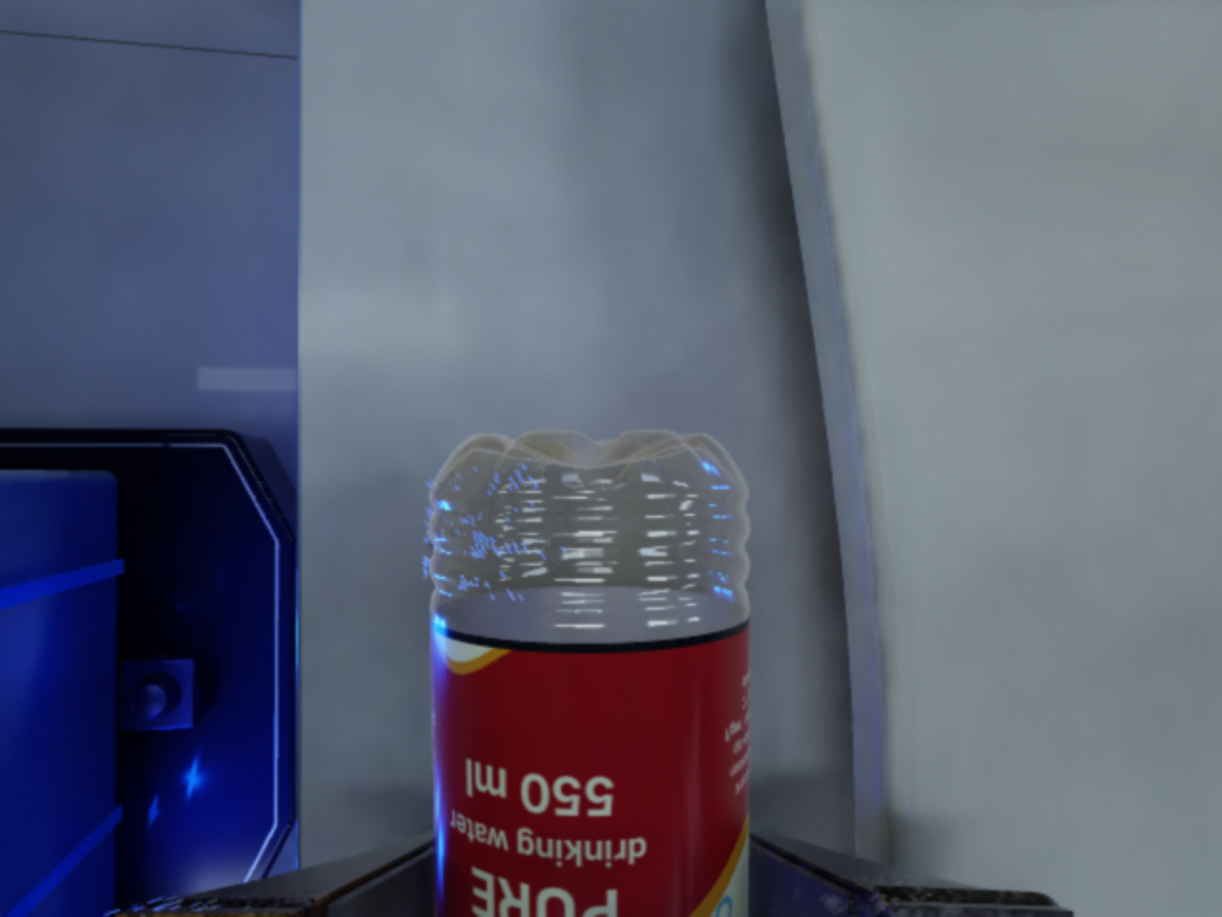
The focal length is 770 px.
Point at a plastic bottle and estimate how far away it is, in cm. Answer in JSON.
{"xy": [602, 629], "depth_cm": 12.9}
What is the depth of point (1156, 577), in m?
0.17
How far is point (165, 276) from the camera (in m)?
0.88
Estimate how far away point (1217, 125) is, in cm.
17.1
